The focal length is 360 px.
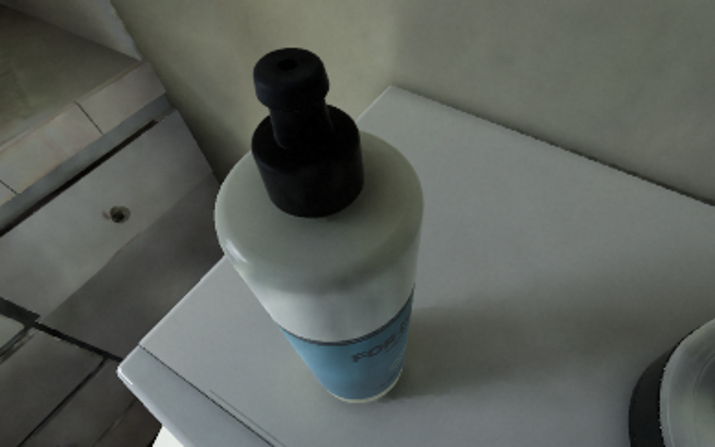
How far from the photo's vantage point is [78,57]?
2.385 ft

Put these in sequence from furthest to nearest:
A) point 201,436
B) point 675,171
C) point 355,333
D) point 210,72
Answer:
point 210,72
point 675,171
point 201,436
point 355,333

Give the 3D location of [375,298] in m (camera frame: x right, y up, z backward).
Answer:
(0.007, -0.023, -0.104)

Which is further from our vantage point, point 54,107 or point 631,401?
point 54,107

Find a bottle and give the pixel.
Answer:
(364, 317)

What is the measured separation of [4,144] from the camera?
1.954 ft

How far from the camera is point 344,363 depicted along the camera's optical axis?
14.4 centimetres

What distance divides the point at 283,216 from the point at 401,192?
0.03m

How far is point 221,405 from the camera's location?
0.780 ft

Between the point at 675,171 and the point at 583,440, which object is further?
the point at 675,171

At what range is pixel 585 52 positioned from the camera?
0.30 metres

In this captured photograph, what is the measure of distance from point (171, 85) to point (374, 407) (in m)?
0.70

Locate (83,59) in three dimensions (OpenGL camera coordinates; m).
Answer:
(-0.466, 0.273, -0.722)

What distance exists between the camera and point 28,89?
67.8cm

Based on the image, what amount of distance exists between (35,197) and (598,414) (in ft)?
2.70

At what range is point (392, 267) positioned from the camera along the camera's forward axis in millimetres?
96

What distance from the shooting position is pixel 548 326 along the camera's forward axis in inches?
9.76

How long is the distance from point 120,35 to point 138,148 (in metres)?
0.18
